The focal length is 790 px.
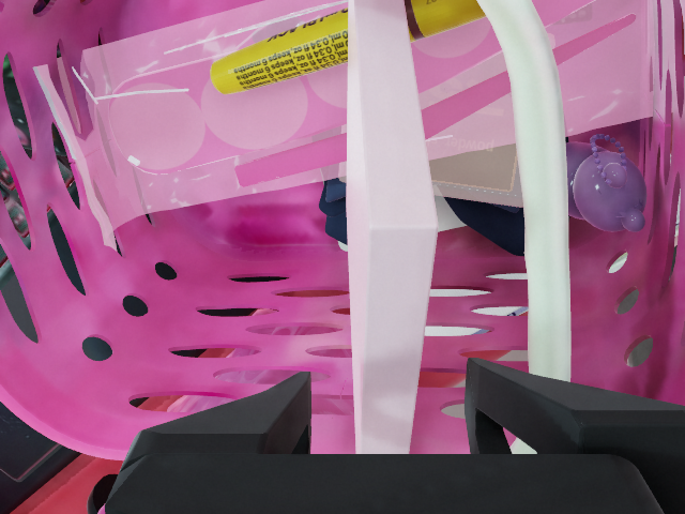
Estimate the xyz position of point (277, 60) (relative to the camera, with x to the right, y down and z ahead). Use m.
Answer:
(-0.022, -0.066, 0.267)

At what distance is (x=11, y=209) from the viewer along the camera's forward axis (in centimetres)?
39.4

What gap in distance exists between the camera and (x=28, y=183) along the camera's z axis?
10.91 inches

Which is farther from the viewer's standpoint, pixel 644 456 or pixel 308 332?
pixel 308 332

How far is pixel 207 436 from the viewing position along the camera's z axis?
0.11m

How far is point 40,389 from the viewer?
0.27 metres

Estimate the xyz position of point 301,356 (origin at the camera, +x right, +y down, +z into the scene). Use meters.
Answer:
(-0.015, 0.036, 0.286)

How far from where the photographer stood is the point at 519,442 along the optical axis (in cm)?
20.2

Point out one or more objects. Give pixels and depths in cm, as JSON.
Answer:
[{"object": "light pink box", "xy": [375, 227], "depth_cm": 14.6}, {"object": "yellow tube", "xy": [307, 44], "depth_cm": 26.2}]

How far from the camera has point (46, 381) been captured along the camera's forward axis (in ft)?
0.89

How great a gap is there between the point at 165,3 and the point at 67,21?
0.05m

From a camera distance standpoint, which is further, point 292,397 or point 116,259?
point 116,259

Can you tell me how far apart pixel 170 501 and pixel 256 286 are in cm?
23.9

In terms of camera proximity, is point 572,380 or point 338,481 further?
point 572,380

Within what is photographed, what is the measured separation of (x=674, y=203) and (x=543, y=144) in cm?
9.3

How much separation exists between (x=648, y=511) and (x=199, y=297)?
0.26m

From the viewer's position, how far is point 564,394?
0.13 m

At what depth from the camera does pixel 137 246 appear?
0.33 meters
